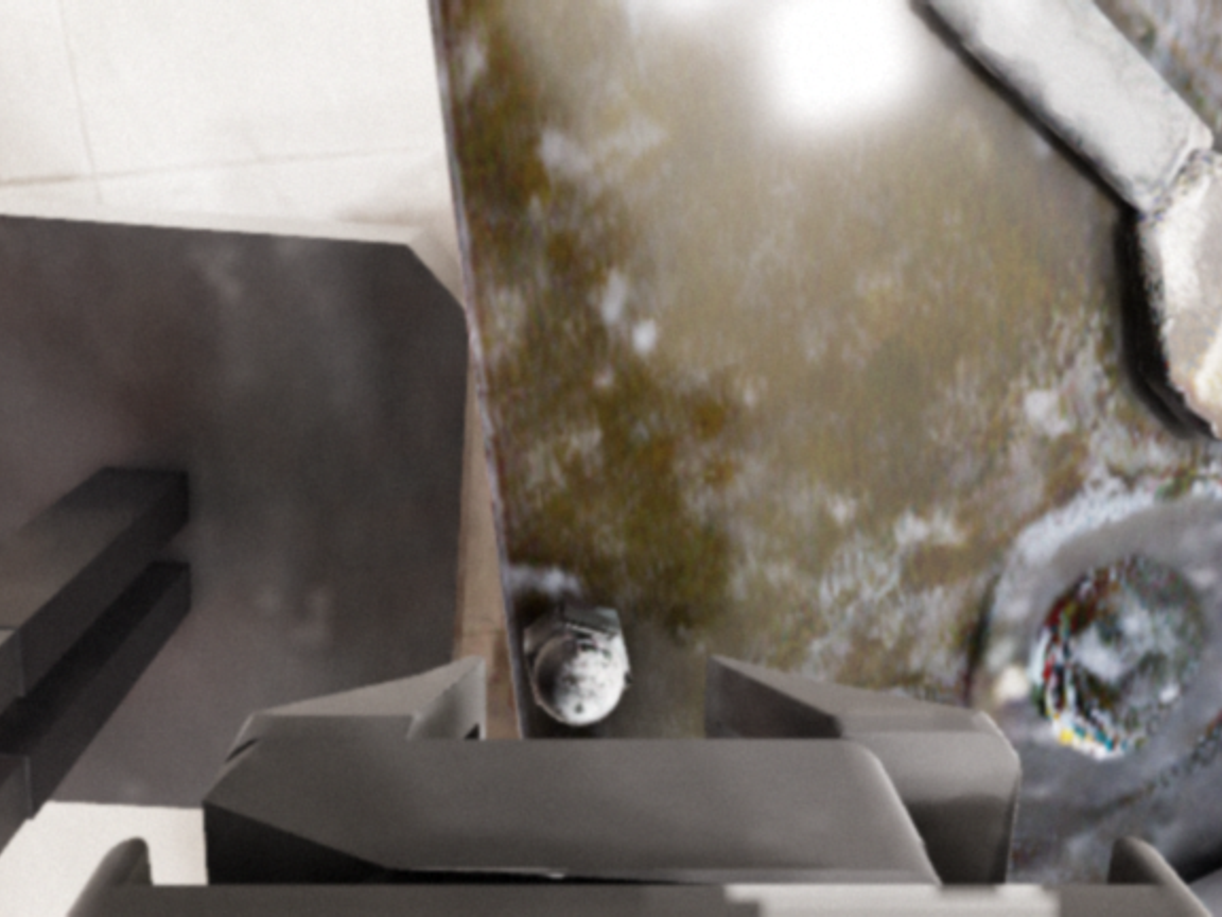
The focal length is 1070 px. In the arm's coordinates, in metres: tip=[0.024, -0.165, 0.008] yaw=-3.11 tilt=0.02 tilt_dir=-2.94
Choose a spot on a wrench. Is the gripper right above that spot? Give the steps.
Wrench: at (1206, 247)
Spot straight below the gripper: (594, 681)
Gap right in the picture ~ 0.102 m
Gap up in the picture ~ 0.079 m
Picture right, in the arm's axes = (cos(yaw), sin(yaw)) = (cos(-3.11), sin(-3.11)) = (-1.000, -0.032)
Picture up, in the arm's axes = (-sin(yaw), cos(yaw)) = (0.032, -1.000)
Move = gap right * picture right + gap up * picture up = 0.102 * (-1.000, -0.032) + 0.079 * (0.032, -1.000) = (-0.099, -0.082) m
Goal = tip + move = (0.024, -0.165) + (-0.099, -0.082) = (-0.075, -0.247) m
Distance to move = sqrt((-0.099)**2 + (-0.082)**2) = 0.129 m
Lined up (within 0.02 m)? 0.129 >= 0.02, so no
